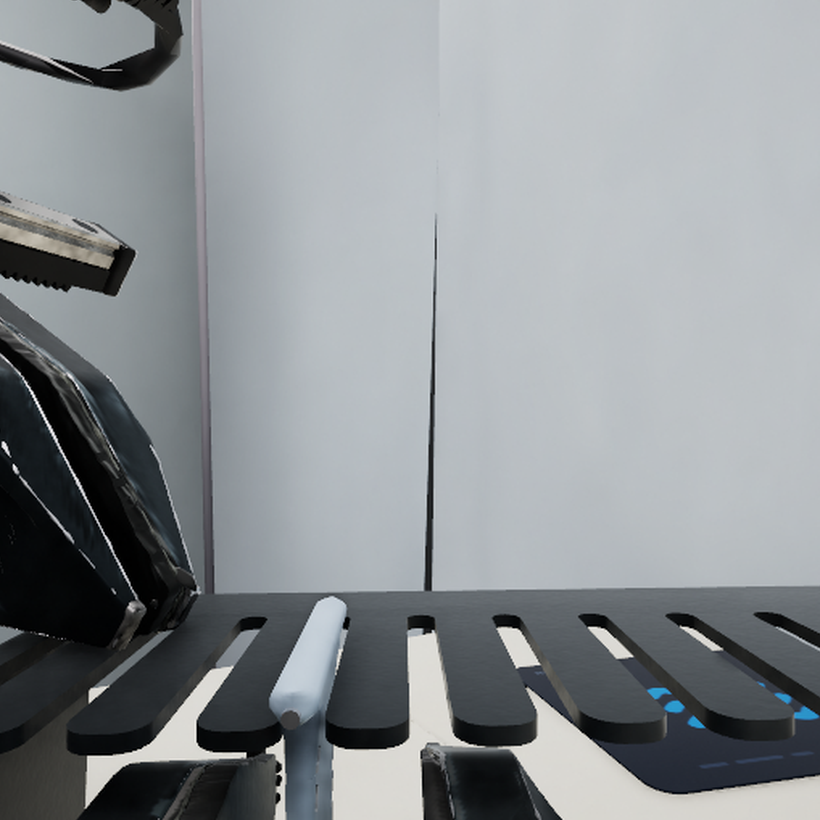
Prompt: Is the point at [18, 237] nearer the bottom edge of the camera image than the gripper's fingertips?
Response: No.

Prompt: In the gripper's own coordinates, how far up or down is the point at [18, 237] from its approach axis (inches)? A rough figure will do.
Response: 3 inches up.

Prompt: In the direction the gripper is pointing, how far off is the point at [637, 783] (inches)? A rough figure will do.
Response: 12 inches.

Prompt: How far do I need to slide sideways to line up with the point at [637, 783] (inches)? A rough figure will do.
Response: 6 inches to the right.

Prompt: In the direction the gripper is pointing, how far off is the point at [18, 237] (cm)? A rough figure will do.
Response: 3 centimetres.

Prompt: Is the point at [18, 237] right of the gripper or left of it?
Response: Left.

